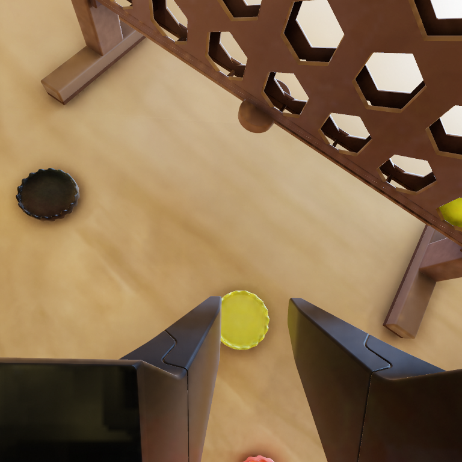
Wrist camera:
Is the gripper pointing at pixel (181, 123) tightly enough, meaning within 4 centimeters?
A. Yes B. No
B. No
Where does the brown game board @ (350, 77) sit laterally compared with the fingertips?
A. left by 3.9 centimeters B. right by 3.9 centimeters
B. right by 3.9 centimeters
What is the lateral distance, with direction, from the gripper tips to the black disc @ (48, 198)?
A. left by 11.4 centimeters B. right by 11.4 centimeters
A. left by 11.4 centimeters
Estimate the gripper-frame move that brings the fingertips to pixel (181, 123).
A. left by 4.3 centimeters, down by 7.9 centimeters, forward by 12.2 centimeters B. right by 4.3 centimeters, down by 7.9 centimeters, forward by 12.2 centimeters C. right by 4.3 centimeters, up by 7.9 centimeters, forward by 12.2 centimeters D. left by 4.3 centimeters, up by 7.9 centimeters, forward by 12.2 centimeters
D. left by 4.3 centimeters, up by 7.9 centimeters, forward by 12.2 centimeters
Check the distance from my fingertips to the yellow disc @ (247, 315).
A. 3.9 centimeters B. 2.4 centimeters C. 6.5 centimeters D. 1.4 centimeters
C. 6.5 centimeters
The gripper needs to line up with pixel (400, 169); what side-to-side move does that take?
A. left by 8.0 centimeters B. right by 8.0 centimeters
B. right by 8.0 centimeters
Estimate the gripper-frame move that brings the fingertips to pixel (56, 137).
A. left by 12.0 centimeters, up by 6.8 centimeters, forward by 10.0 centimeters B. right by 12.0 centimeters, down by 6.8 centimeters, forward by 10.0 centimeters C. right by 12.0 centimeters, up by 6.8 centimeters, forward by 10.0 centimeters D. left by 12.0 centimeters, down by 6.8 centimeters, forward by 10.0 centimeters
A. left by 12.0 centimeters, up by 6.8 centimeters, forward by 10.0 centimeters
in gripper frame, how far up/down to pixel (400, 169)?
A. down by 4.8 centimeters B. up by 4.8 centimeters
B. up by 4.8 centimeters
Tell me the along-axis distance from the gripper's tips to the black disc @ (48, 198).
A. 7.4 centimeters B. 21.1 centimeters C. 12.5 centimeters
A. 7.4 centimeters
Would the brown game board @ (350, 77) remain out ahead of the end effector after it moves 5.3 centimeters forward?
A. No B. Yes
A. No
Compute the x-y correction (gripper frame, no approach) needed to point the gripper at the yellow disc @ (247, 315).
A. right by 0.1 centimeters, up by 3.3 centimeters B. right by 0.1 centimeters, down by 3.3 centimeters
B. right by 0.1 centimeters, down by 3.3 centimeters
